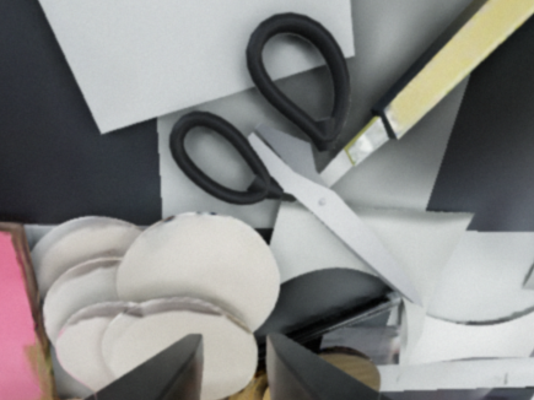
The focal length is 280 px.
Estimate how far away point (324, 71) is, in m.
0.121
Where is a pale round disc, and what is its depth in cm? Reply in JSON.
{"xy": [76, 339], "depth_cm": 13.9}
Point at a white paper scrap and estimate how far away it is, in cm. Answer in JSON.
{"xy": [532, 325], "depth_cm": 18.3}
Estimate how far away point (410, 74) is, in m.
0.118
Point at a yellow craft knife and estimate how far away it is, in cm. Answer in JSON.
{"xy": [392, 118], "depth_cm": 11.9}
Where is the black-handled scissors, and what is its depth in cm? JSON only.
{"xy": [319, 196], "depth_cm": 13.1}
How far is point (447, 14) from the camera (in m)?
0.116
